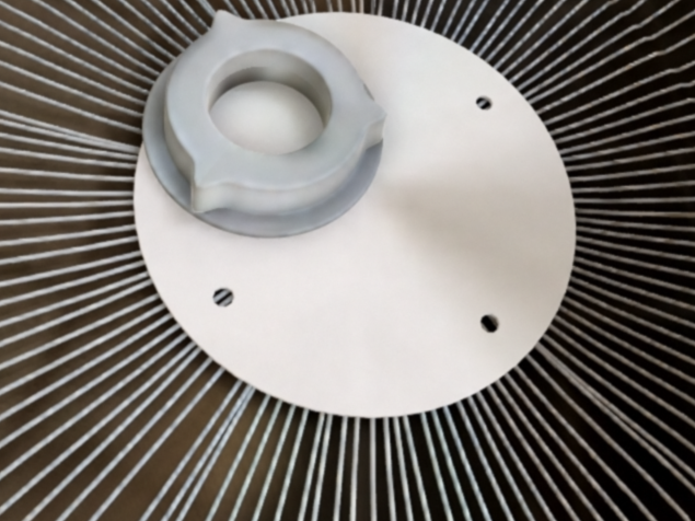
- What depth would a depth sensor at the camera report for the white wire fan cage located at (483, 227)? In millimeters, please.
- 209 mm
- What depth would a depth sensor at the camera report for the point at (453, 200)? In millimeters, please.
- 211 mm
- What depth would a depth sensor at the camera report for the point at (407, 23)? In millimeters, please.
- 231 mm
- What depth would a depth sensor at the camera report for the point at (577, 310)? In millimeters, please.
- 211 mm
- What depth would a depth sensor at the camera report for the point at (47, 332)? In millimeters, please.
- 187 mm
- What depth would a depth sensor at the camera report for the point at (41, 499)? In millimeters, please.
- 174 mm
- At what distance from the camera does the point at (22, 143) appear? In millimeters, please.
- 204 mm
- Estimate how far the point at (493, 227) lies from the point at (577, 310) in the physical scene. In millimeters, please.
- 34 mm
